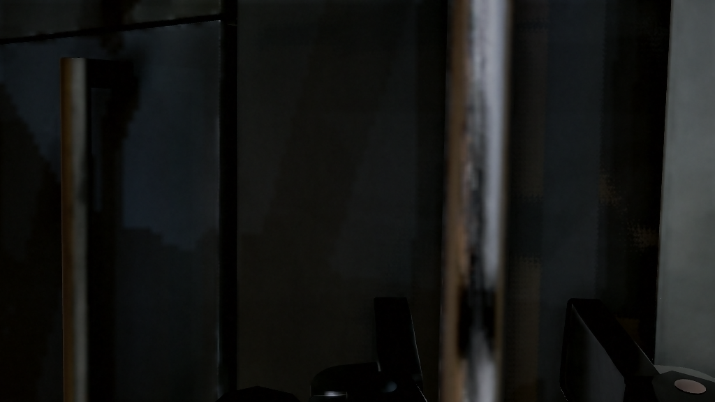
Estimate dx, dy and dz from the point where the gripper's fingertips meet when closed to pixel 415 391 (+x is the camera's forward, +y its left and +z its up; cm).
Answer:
(-4.8, 1.8, 0.1)

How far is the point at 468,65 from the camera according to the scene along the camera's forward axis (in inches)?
6.69

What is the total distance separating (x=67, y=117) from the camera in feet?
0.872

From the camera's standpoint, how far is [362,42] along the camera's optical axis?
23.1 centimetres

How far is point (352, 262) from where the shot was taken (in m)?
0.238

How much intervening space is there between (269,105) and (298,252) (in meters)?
0.049

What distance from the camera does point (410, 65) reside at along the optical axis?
221 mm

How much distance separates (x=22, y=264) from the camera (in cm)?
34.6

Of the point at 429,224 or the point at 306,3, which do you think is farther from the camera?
the point at 306,3

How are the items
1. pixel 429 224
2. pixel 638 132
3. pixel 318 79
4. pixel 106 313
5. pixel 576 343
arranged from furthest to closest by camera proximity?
pixel 106 313, pixel 318 79, pixel 429 224, pixel 638 132, pixel 576 343

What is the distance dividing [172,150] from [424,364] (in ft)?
0.397

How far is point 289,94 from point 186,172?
0.053 metres

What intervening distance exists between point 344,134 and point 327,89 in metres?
0.015

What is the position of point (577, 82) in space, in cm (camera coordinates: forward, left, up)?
(19.2, -5.4, 2.9)

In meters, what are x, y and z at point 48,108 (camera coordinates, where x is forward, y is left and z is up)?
(0.326, 0.129, 0.039)

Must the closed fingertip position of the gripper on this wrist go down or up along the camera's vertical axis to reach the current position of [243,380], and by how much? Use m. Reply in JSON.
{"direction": "down", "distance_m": 0.032}

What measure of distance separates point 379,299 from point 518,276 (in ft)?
0.187

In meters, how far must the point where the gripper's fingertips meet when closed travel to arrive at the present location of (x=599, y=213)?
0.047

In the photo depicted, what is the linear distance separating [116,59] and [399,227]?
5.49 inches

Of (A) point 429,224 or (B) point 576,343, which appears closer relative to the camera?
(B) point 576,343

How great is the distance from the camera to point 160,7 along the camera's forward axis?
0.279 meters

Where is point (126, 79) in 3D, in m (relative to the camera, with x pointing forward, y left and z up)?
(0.281, 0.083, 0.044)

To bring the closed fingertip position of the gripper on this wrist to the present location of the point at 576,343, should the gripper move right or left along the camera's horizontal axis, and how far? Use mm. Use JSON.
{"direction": "right", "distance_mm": 18}

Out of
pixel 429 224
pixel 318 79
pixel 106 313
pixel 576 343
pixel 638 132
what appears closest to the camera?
pixel 576 343

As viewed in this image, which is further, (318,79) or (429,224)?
(318,79)

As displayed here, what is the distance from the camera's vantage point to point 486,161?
17.1 centimetres

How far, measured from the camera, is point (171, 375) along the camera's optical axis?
0.943ft
